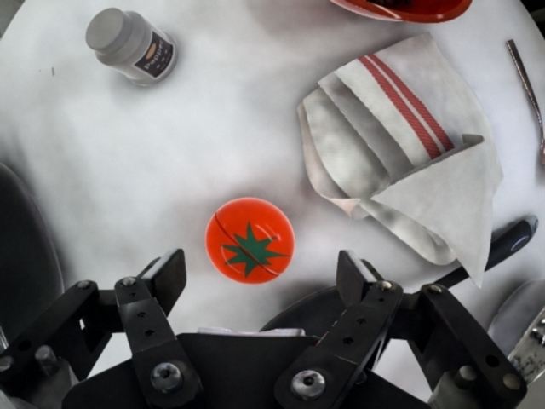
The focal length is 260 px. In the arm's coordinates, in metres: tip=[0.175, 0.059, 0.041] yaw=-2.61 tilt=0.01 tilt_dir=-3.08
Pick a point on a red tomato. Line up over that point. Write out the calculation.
Red tomato: at (257, 239)
Where the gripper would land: (262, 248)
Error right in the image ≈ -0.003 m
Error up in the image ≈ 0.006 m
Image right, in the arm's axes = (cos(yaw), sin(yaw)) = (cos(-2.61), sin(-2.61)) = (-0.862, -0.507)
Image up, in the arm's axes = (-sin(yaw), cos(yaw)) = (0.507, -0.862)
Move = error right × image right + error up × image up = -0.003 × (-0.862, -0.507) + 0.006 × (0.507, -0.862) = (0.006, -0.004) m
Goal = tip + move = (0.175, 0.059) + (0.006, -0.004) = (0.181, 0.055) m
Length of the move = √(0.006² + (-0.004)²) = 0.007 m
Lined up to begin with (within 0.02 m)? 0.007 < 0.02, so yes
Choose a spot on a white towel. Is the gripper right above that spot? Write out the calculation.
White towel: at (421, 129)
Where the gripper would land: (262, 248)
Error right in the image ≈ 0.095 m
Error up in the image ≈ 0.074 m
Image right, in the arm's axes = (cos(yaw), sin(yaw)) = (cos(-2.61), sin(-2.61)) = (-0.862, -0.507)
Image up, in the arm's axes = (-sin(yaw), cos(yaw)) = (0.507, -0.862)
Move = error right × image right + error up × image up = 0.095 × (-0.862, -0.507) + 0.074 × (0.507, -0.862) = (-0.044, -0.112) m
Goal = tip + move = (0.175, 0.059) + (-0.044, -0.112) = (0.131, -0.053) m
Length of the move = √((-0.044)² + (-0.112)²) = 0.120 m
Lined up (within 0.02 m)? 0.120 ≥ 0.02, so no
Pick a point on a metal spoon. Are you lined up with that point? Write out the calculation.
Metal spoon: at (516, 54)
Where the gripper would land: (262, 248)
Error right in the image ≈ 0.260 m
Error up in the image ≈ 0.179 m
Image right, in the arm's axes = (cos(yaw), sin(yaw)) = (cos(-2.61), sin(-2.61)) = (-0.862, -0.507)
Image up, in the arm's axes = (-sin(yaw), cos(yaw)) = (0.507, -0.862)
Move = error right × image right + error up × image up = 0.260 × (-0.862, -0.507) + 0.179 × (0.507, -0.862) = (-0.133, -0.286) m
Goal = tip + move = (0.175, 0.059) + (-0.133, -0.286) = (0.042, -0.227) m
Length of the move = √((-0.133)² + (-0.286)²) = 0.315 m
Lined up (within 0.02 m)? 0.315 ≥ 0.02, so no
